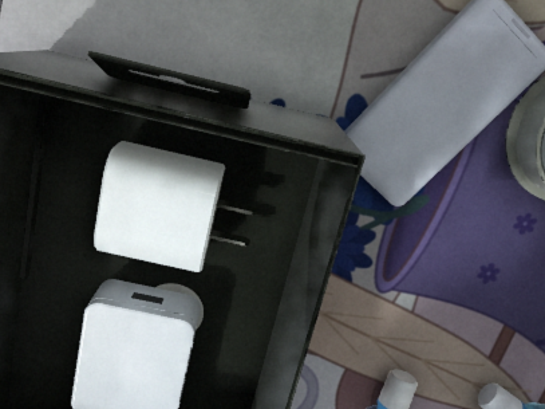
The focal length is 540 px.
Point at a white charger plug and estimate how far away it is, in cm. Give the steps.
Pixel: (141, 330)
Edge pixels: (79, 349), (185, 372)
Apparent size = √((185 − 79)² + (372 − 349)²) = 108 px
Physical size ≈ 4.4 cm
Distance = focal length × physical size ÷ apparent size = 540 × 4.4 ÷ 108 = 22.0 cm
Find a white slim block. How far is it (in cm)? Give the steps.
Pixel: (445, 105)
Edge pixels: (365, 178), (522, 21)
Apparent size = √((522 − 365)² + (178 − 21)²) = 222 px
Physical size ≈ 8.0 cm
Distance = focal length × physical size ÷ apparent size = 540 × 8.0 ÷ 222 = 19.5 cm
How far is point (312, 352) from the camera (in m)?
0.25
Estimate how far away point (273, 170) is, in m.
0.22
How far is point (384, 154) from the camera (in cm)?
21.5
